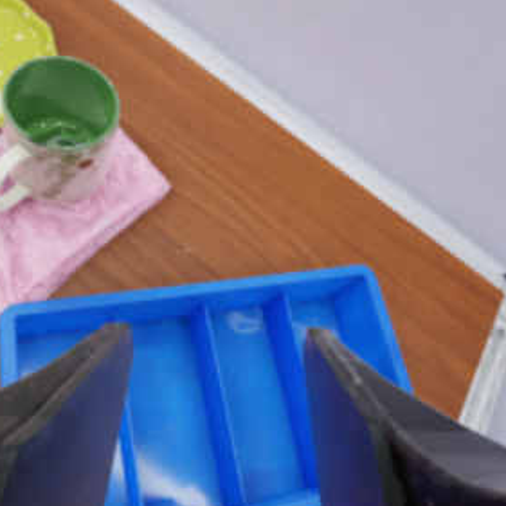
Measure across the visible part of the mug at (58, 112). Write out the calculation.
Real size ≈ 14.0 cm
Opposite edges: (40, 199), (71, 57)
Size in the image = √((71 - 40)² + (199 - 57)²) = 145 px
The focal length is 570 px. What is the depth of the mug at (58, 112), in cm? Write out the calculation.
Distance from the camera = focal length · real size / size in the image = 570 · 14.0 / 145 = 55.0 cm
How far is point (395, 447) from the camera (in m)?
0.08
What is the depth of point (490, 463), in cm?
6.8
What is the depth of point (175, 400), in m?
0.54
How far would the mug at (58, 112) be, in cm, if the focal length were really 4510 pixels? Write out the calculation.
Distance from the camera = focal length · real size / size in the image = 4510 · 14.0 / 145 = 435.4 cm
